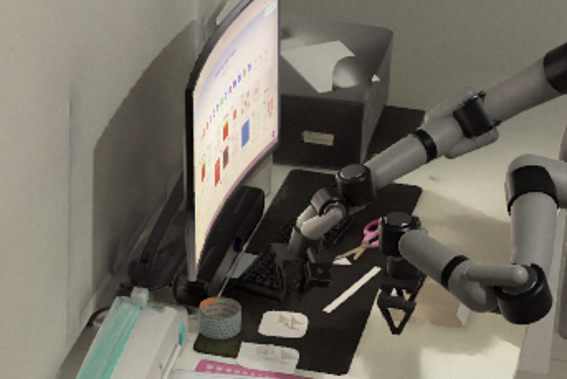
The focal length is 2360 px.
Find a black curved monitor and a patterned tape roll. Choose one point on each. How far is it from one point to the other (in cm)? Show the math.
Black curved monitor: at (240, 103), depth ≈ 447.3 cm
Patterned tape roll: at (228, 313), depth ≈ 435.8 cm
Difference across the image ≈ 39.6 cm
Depth difference = 447.3 − 435.8 = 11.5 cm
Total distance = √(difference across the image² + depth difference²) = √(39.6² + 11.5²) = 41.2 cm
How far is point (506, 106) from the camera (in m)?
4.363
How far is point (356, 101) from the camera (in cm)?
483.5
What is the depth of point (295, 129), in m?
4.879
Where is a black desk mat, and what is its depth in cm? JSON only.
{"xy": [314, 348], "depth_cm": 430.4}
